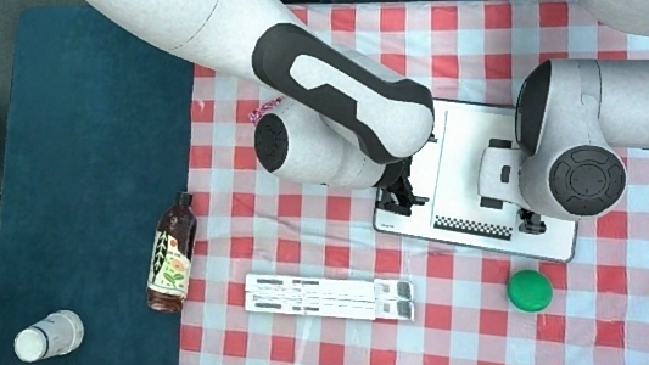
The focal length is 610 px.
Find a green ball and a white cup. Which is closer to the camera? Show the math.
Green ball: pixel (540, 292), depth ≈ 88.2 cm
White cup: pixel (65, 332), depth ≈ 106.8 cm
Comparison: 88.2 < 106.8
Closer: green ball
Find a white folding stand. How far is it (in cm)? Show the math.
Position in the image: (259, 299)
Endpoints: (246, 293), (412, 300)
Apparent size = √((412 - 246)² + (300 - 293)²) = 166 px
Physical size ≈ 27.4 cm
Depth = focal length × physical size / apparent size = 610 × 27.4 / 166 = 100.7 cm
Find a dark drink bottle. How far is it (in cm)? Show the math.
Position in the image: (174, 276)
Endpoints: (163, 311), (180, 204)
Apparent size = √((180 - 163)² + (311 - 204)²) = 108 px
Physical size ≈ 18.0 cm
Depth = focal length × physical size / apparent size = 610 × 18.0 / 108 = 101.7 cm
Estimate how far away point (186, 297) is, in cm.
107.2
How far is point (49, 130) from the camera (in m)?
1.156
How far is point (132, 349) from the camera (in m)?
1.091
